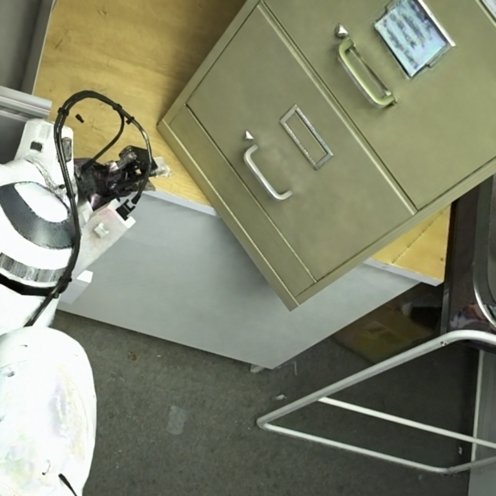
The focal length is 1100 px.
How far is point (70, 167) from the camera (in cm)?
131.6
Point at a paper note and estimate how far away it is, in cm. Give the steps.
Location: (405, 27)
Opposite edges: (390, 11), (427, 60)
Size in the image = √((427 - 390)² + (60 - 11)²) = 61 px
True size ≈ 7.3 cm
Distance from the camera = focal length · true size / size in the image = 1100 · 7.3 / 61 = 131.6 cm
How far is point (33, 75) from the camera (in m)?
1.547
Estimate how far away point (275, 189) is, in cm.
166.9
